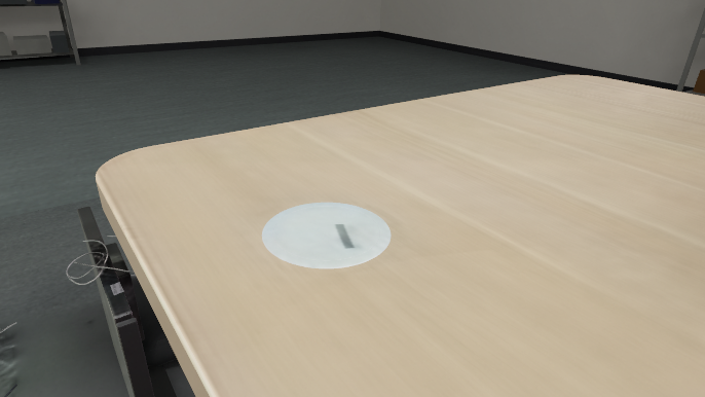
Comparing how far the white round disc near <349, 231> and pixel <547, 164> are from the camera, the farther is pixel <547, 164>.
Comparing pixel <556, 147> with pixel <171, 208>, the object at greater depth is pixel <556, 147>.
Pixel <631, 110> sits 52.4 centimetres from the camera.
